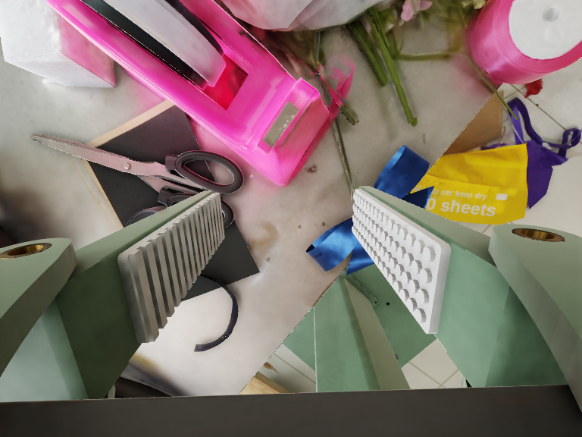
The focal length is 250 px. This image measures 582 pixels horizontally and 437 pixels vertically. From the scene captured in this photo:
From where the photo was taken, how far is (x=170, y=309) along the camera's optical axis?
64 millimetres

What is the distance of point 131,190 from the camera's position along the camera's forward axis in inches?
9.82

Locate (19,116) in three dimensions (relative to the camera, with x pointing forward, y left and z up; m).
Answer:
(0.246, 0.267, 0.100)

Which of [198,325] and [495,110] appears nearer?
[198,325]

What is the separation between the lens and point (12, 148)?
0.253m

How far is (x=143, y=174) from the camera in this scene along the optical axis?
239 millimetres

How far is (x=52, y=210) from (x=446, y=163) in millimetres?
1103

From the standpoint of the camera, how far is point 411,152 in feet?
0.692

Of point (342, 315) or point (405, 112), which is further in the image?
point (342, 315)

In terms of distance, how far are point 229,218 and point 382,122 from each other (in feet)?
0.544

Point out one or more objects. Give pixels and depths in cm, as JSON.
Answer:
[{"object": "scissors", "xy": [149, 176], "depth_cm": 24.2}, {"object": "black card", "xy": [142, 134], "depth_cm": 23.7}, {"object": "purple ribbon", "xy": [540, 168], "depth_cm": 102.1}]

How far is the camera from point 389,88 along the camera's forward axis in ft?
0.721

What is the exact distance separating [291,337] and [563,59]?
3.074ft

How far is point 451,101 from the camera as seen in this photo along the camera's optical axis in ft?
0.717

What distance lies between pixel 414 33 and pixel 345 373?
0.530 metres

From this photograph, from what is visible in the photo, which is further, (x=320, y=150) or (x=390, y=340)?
(x=390, y=340)

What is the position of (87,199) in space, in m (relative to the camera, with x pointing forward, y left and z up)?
(0.257, 0.209, 0.019)

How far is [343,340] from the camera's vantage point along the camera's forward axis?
56.5 cm
